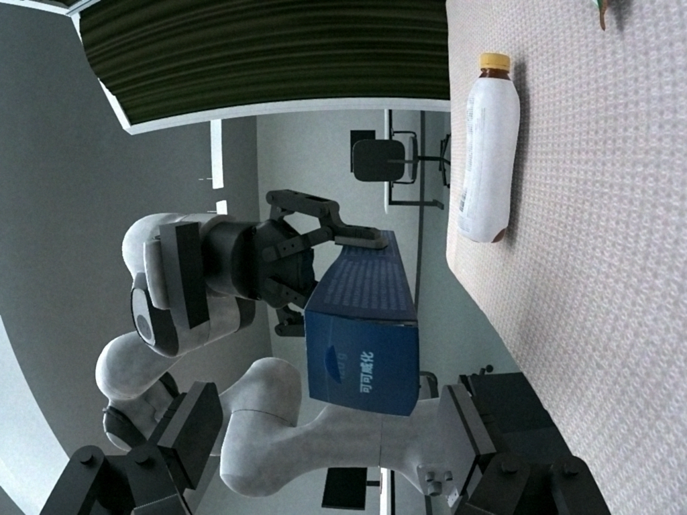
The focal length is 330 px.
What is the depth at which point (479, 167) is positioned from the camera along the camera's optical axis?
12.92 inches

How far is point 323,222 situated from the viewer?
0.259 meters

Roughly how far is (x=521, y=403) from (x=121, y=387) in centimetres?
64.9

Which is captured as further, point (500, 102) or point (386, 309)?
point (500, 102)

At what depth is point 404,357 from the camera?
13.0 cm

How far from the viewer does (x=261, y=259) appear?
29.1 centimetres

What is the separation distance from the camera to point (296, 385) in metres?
0.524

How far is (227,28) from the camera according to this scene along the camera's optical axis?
63.8 cm

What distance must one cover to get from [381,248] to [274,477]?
377 millimetres

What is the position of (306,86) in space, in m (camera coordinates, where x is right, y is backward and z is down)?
(-0.103, -0.823, -0.474)

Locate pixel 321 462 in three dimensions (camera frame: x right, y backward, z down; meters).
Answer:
(-0.033, -0.421, 0.303)

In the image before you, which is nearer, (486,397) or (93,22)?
(486,397)

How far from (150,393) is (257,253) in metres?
0.518

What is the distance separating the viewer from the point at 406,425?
428 millimetres

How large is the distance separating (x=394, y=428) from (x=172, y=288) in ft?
1.162

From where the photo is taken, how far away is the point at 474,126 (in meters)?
0.314

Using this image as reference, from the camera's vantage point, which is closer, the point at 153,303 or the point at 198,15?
the point at 153,303
